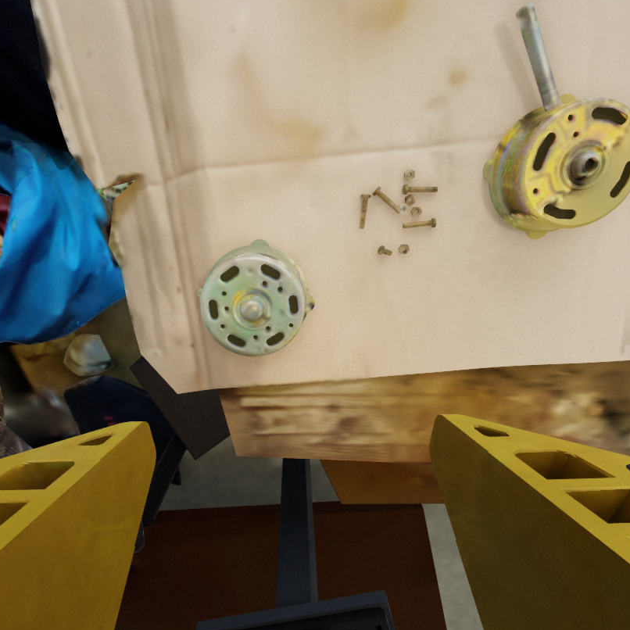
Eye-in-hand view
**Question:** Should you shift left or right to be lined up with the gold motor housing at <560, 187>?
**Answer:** right

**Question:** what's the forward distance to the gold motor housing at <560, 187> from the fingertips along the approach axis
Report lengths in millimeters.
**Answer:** 173

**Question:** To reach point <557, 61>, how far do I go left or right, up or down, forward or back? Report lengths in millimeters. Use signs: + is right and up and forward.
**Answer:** +177, +104, +219

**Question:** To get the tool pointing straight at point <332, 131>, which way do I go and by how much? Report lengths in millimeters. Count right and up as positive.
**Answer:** +34, +64

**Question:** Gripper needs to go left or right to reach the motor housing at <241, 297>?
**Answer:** left

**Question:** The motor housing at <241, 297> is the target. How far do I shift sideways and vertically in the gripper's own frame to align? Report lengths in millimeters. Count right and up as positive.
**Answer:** -31, -36

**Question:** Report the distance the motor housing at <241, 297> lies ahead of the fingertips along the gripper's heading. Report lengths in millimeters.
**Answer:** 165

